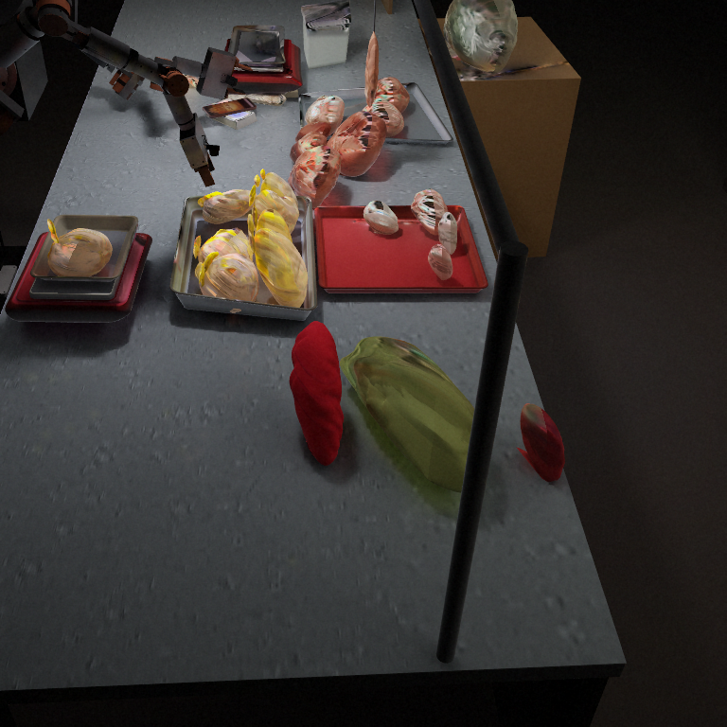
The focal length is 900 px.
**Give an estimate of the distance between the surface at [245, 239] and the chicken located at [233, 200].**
0.19m.

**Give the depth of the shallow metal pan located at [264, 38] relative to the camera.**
3.26m.

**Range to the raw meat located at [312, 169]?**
2.58m.

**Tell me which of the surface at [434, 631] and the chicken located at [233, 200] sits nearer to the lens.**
The surface at [434, 631].

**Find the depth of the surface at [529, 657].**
1.52m.

